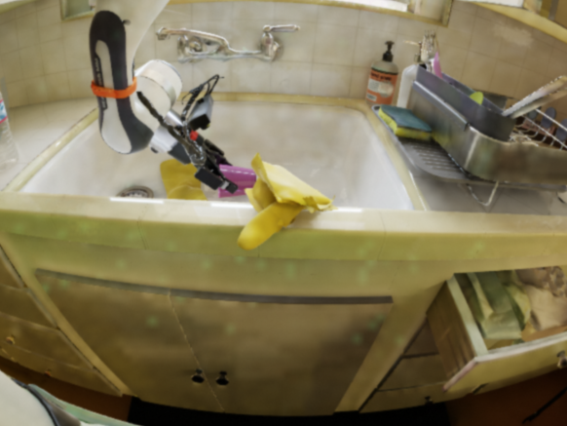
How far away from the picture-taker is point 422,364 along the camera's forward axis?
0.621 meters

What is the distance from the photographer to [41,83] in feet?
2.529

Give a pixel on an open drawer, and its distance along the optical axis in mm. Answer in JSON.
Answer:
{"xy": [454, 353], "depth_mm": 399}

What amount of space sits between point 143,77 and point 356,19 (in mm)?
540

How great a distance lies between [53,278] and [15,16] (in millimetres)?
889

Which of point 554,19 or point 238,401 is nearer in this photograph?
point 554,19

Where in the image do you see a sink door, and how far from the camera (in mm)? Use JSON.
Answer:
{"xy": [273, 374], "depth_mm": 641}

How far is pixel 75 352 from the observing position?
657mm

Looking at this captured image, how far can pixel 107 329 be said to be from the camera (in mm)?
553

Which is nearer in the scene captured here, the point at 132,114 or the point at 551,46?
the point at 132,114

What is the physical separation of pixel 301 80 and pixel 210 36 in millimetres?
278

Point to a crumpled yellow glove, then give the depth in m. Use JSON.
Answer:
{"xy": [273, 188], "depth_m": 0.344}

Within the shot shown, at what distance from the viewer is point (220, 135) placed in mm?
843

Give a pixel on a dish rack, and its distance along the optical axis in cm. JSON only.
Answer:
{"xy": [487, 160], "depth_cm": 37.7}

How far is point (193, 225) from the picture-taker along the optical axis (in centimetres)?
37.2

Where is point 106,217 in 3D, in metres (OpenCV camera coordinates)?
(-0.234, 0.007, 0.372)

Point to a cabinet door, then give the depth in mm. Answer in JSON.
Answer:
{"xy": [170, 367], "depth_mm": 644}

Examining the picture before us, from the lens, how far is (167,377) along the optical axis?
27.30 inches

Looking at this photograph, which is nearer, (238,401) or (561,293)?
(561,293)

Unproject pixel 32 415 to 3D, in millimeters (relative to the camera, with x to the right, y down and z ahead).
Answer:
(-133, 104, 102)

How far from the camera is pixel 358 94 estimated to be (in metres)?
0.809

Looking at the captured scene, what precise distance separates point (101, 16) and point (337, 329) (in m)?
0.582
